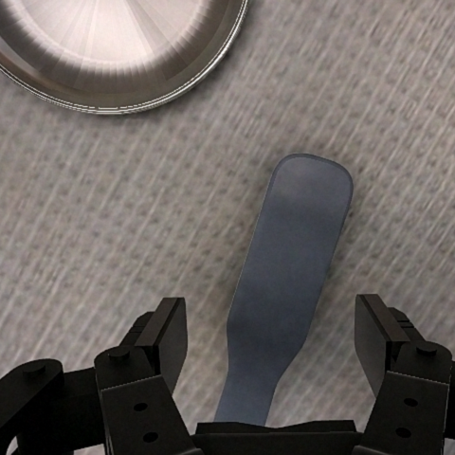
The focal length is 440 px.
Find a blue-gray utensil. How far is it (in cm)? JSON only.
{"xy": [290, 294], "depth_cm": 20.5}
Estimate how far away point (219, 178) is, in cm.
22.4
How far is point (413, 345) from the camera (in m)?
0.11
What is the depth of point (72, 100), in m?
0.20
